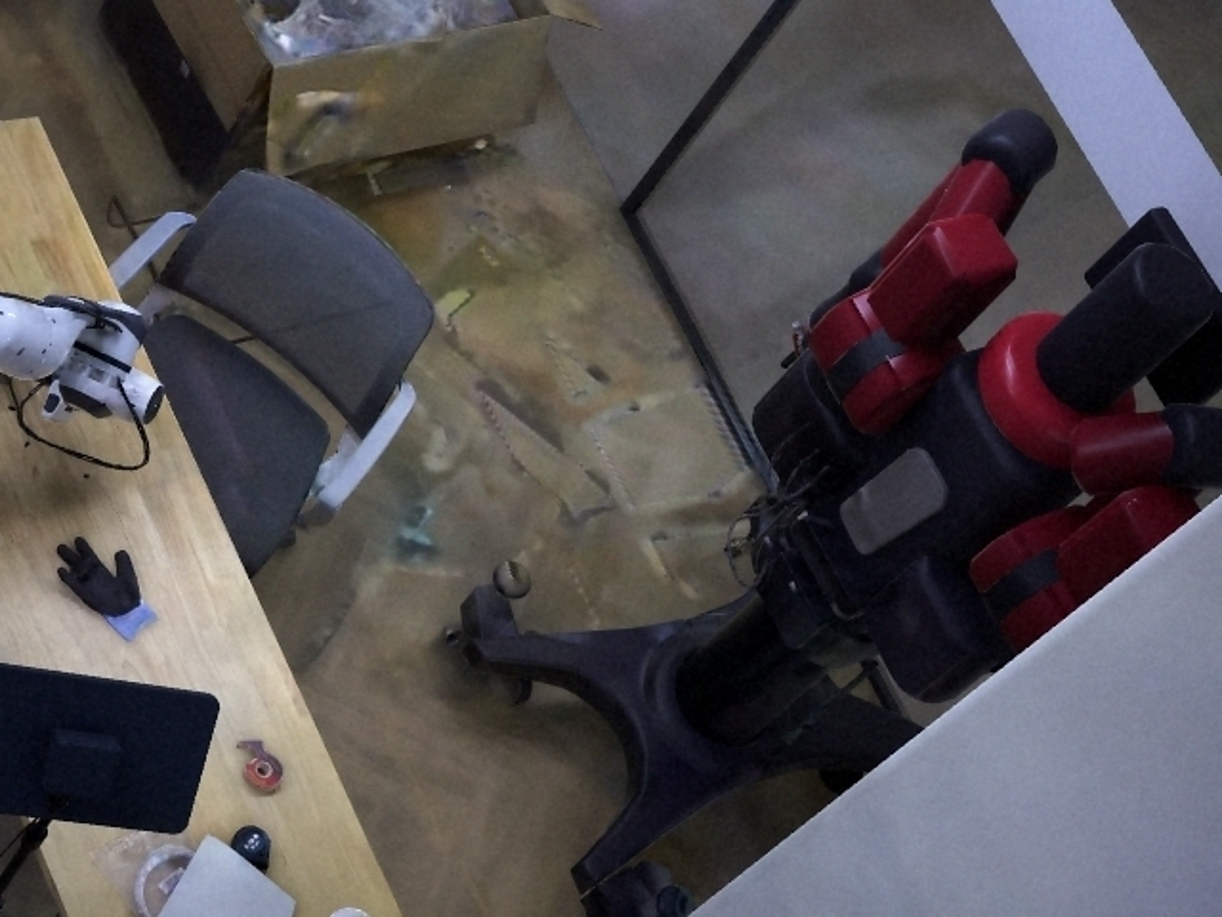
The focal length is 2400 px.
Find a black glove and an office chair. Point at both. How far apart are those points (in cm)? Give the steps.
Black glove: pixel (115, 591), depth ≈ 392.2 cm
Office chair: pixel (235, 405), depth ≈ 451.4 cm
Offset in the image plane ≈ 33.2 cm
Depth offset = 451.4 - 392.2 = 59.2 cm
Total distance = sqrt(offset in the image plane^2 + depth offset^2) = sqrt(33.2^2 + 59.2^2) = 67.9 cm
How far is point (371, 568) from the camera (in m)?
5.015
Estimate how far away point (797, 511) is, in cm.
438.9
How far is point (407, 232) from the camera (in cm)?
553.2
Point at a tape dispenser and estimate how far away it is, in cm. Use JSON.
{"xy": [264, 757], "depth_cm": 388.6}
